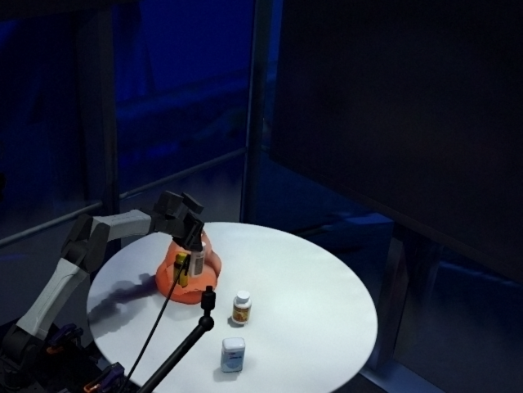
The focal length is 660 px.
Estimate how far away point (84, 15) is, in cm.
241.8
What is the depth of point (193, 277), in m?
2.113
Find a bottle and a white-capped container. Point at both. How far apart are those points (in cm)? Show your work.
Bottle: pixel (243, 316), depth ≈ 196.3 cm
White-capped container: pixel (233, 363), depth ≈ 178.3 cm
Offset in the image plane ≈ 9.7 cm
Depth offset = 196.3 − 178.3 = 18.0 cm
Distance = √(offset in the image plane² + depth offset²) = √(9.7² + 18.0²) = 20.4 cm
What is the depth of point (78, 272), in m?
1.644
